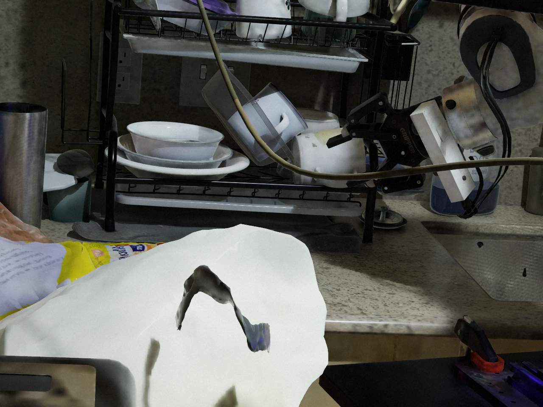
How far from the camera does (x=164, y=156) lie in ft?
5.910

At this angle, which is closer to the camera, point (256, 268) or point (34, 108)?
point (256, 268)

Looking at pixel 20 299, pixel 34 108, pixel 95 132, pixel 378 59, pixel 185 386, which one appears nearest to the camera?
pixel 185 386

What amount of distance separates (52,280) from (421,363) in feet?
1.455

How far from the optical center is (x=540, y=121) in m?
1.557

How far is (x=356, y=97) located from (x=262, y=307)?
1.041 m

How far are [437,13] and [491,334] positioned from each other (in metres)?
0.701

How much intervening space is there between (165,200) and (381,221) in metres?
0.388

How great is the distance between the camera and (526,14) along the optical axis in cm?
151.4

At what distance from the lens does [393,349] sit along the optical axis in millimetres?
1580

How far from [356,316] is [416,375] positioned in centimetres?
17.2

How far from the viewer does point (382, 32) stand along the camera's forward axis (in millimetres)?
1846

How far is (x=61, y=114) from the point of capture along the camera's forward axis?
186.8cm

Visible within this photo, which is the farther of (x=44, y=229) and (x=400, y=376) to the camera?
(x=44, y=229)

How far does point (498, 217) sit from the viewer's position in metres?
2.086

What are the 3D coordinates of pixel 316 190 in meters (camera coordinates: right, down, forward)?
(0.068, -0.019, 1.830)

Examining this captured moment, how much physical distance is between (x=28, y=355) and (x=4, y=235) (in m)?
0.592

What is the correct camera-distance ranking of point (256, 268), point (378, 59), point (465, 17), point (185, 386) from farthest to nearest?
point (378, 59), point (465, 17), point (256, 268), point (185, 386)

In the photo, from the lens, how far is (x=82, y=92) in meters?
2.005

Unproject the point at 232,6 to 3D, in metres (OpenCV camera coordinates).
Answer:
(-0.064, -0.328, 2.003)

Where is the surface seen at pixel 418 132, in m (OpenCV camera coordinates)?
(0.187, -0.090, 1.532)

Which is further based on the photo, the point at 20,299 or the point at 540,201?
the point at 540,201

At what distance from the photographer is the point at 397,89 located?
73.15 inches
